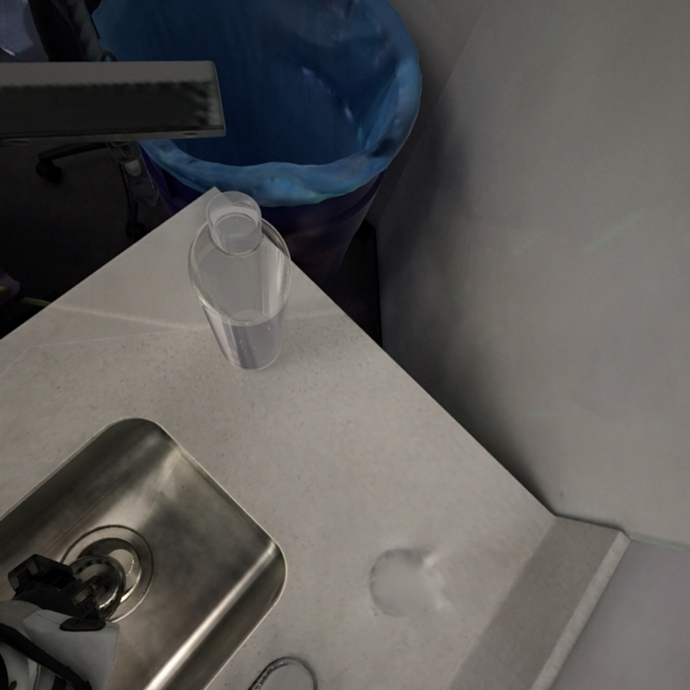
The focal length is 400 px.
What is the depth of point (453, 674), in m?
0.44
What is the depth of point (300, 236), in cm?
75.9
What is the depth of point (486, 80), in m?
0.70
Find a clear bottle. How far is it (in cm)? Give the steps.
Pixel: (226, 296)
Opposite edges: (197, 297), (289, 293)
Size in pixels = √((289 - 197)² + (297 - 293)²) = 92 px
Physical size ≈ 6.3 cm
Depth = focal length × physical size / size in pixels = 400 × 6.3 / 92 = 27.4 cm
